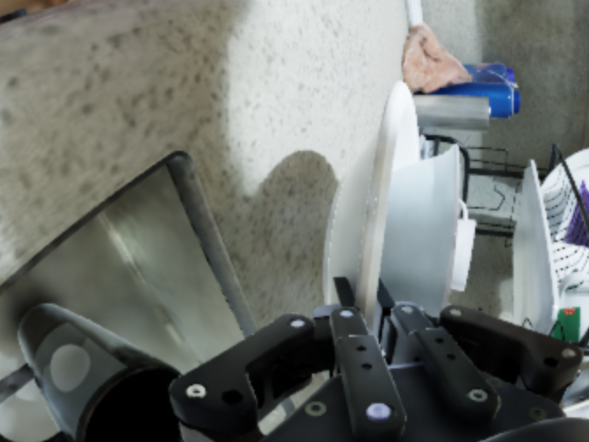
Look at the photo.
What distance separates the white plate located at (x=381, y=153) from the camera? 138 mm
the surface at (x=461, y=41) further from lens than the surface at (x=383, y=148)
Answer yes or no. yes
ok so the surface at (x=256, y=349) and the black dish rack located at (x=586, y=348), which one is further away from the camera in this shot the black dish rack located at (x=586, y=348)
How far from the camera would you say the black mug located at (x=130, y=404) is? 214 mm
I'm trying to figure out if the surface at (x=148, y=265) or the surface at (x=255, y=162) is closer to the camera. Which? the surface at (x=255, y=162)
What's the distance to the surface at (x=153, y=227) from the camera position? 258 mm
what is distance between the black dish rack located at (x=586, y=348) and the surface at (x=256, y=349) 427 mm
